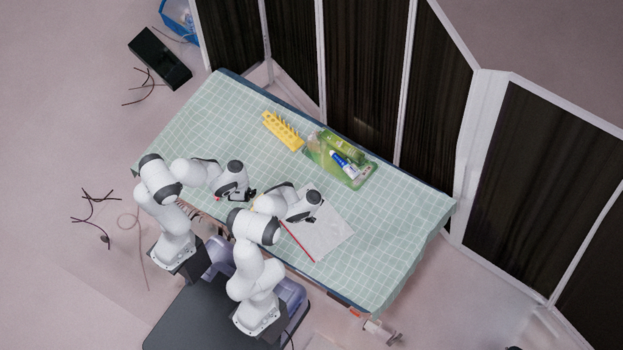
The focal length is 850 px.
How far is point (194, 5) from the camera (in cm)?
403.6
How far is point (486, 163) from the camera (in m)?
3.690
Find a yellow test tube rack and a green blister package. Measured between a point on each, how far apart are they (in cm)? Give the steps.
Yellow test tube rack: at (289, 141), depth: about 413.1 cm
Green blister package: at (319, 153), depth: about 407.1 cm
Difference across the image: about 15.4 cm
Depth difference = 413.1 - 407.1 = 6.0 cm
Straight-line distance = sqrt(difference across the image^2 + depth difference^2) = sqrt(15.4^2 + 6.0^2) = 16.5 cm
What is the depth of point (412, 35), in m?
3.573
